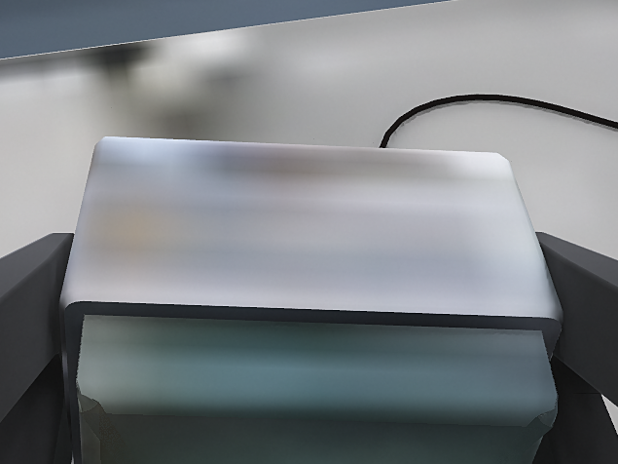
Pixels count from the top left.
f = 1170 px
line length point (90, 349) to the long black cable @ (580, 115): 373mm.
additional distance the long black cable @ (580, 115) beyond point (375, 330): 343mm.
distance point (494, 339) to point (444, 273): 8mm.
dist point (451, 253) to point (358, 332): 13mm.
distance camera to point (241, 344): 105mm.
